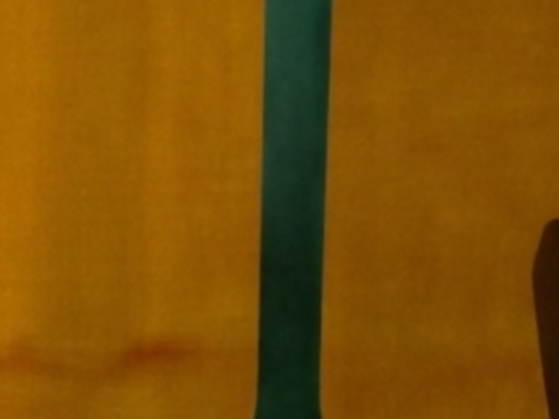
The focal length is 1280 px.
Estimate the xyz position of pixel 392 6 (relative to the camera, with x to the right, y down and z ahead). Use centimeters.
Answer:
(2.5, -4.6, 28.8)

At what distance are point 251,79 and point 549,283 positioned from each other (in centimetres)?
15.1

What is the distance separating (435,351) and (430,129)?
0.164 ft

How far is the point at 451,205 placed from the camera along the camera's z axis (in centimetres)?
29.0

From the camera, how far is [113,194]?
28.9 centimetres

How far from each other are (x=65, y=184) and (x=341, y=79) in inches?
2.63

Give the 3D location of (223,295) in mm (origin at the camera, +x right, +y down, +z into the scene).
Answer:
(-13, 19, 290)

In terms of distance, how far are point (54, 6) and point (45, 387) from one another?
0.283ft

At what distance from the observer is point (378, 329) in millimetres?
291

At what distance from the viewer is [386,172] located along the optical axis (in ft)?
0.949

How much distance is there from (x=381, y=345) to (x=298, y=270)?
0.136 meters

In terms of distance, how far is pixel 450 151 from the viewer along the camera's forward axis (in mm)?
289

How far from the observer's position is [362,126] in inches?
11.38

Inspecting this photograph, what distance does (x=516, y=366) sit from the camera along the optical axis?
29.0 centimetres

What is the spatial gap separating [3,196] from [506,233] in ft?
0.374

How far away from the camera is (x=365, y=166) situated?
28.9 centimetres

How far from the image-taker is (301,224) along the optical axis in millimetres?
158

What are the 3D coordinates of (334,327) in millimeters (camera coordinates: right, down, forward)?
(12, 27, 291)
